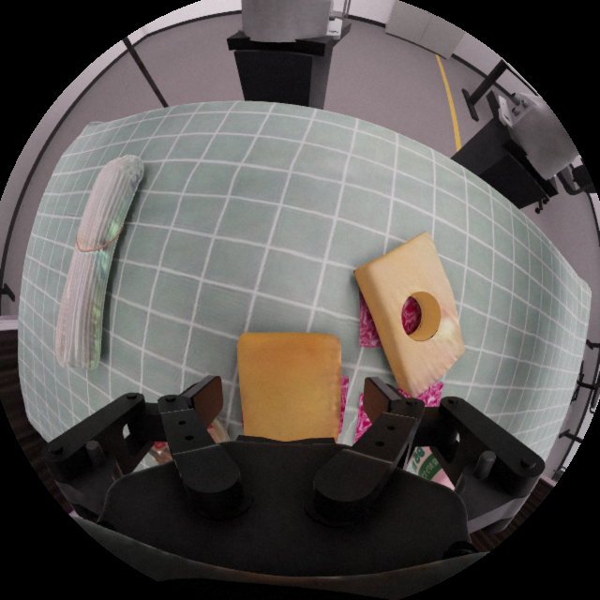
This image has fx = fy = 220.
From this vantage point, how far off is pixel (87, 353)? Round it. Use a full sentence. Pixel (87, 353) sits 5 inches from the camera.
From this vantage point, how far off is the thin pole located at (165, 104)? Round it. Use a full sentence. The thin pole located at (165, 104) sits 22 inches from the camera.
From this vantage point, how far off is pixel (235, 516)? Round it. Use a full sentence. Pixel (235, 516) sits 1 inch from the camera.
